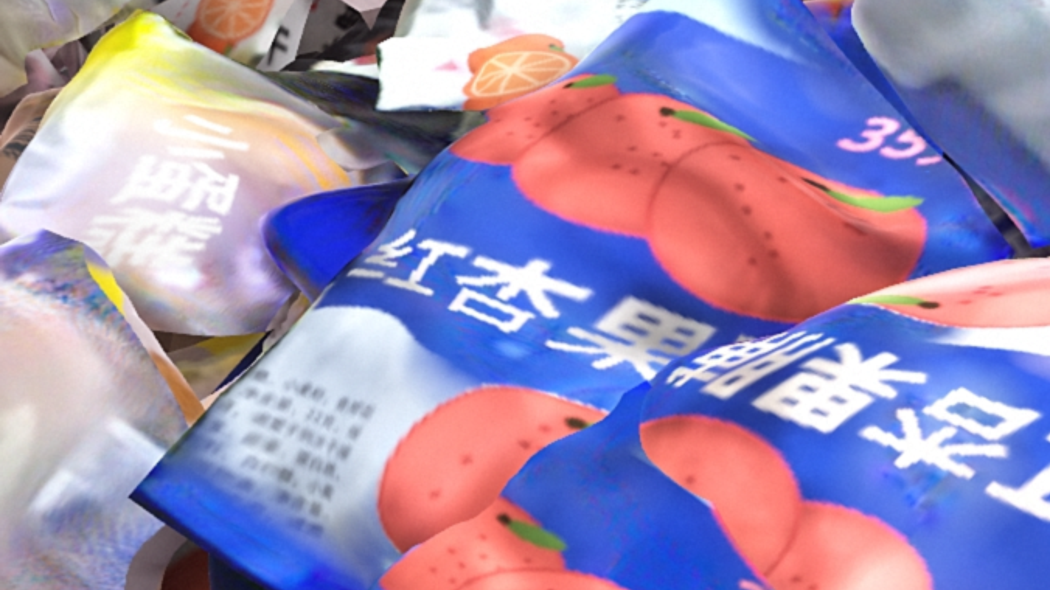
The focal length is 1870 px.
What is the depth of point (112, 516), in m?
0.463
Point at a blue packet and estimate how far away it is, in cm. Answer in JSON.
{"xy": [771, 174], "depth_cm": 50.2}
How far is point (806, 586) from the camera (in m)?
0.412
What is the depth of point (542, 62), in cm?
55.4
